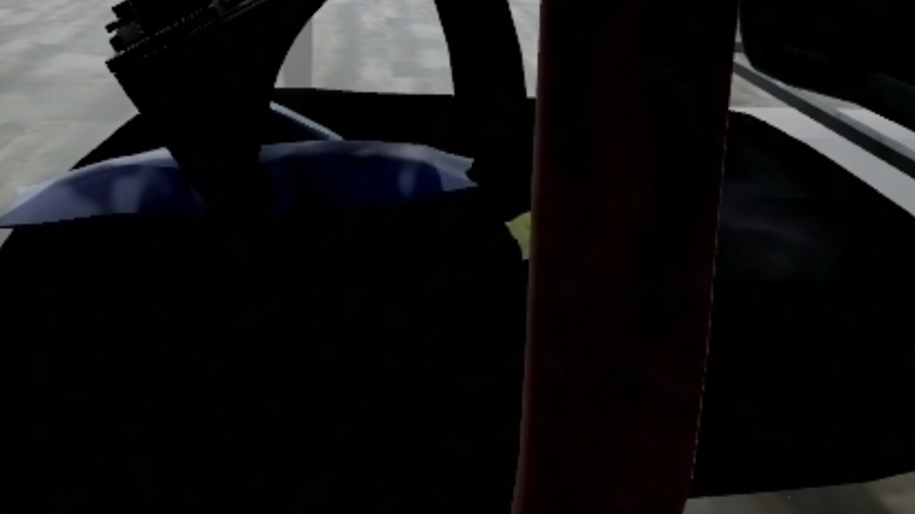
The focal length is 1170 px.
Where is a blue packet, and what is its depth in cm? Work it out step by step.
Pixel: (369, 168)
Edges: (17, 197), (469, 179)
Size in the image = sqrt((469 - 17)^2 + (197 - 179)^2) = 452 px
Physical size ≈ 20.4 cm
Depth = focal length * physical size / size in the image = 1170 * 20.4 / 452 = 52.8 cm
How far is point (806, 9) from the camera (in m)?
0.84
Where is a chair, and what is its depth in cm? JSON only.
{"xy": [725, 328], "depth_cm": 48.6}
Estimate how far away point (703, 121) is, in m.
0.34
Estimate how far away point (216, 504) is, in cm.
41.0
